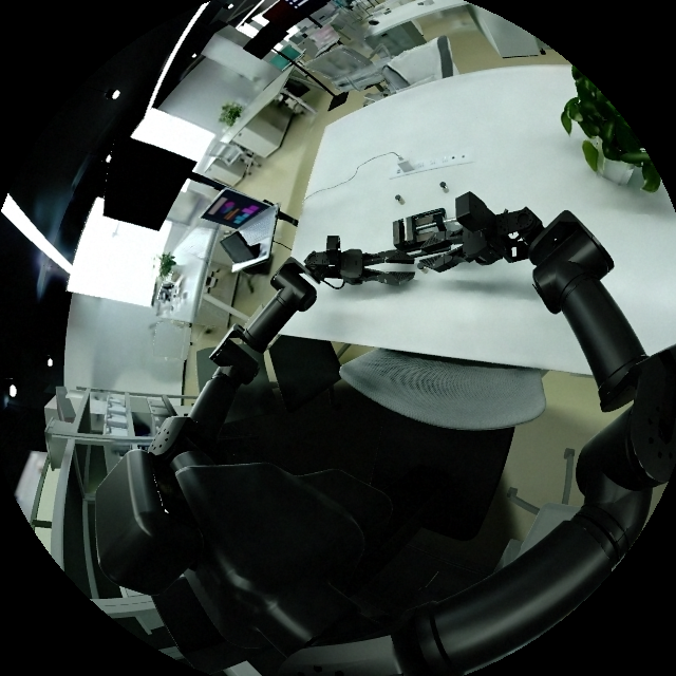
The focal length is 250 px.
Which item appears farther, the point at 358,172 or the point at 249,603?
the point at 358,172

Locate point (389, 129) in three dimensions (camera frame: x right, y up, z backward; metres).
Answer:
(0.207, 0.843, -0.740)

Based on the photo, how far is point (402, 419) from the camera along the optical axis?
101.4 centimetres

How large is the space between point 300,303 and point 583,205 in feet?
2.57

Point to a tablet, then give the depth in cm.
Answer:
(238,249), 100.0 cm

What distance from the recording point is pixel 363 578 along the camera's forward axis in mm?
396

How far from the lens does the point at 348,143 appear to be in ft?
2.91

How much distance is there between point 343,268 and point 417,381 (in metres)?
0.32

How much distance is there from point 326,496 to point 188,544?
0.26 meters

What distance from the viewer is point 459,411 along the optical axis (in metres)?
0.39

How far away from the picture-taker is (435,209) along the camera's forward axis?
1.921ft

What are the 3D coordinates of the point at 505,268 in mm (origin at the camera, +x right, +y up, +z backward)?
(383, 158, -464)

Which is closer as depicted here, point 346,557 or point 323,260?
point 346,557

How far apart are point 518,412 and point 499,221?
0.999 feet

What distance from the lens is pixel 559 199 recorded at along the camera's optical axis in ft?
1.19

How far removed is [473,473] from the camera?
76.9cm

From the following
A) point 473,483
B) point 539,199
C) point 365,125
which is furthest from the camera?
point 365,125

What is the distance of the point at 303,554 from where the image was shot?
0.19m
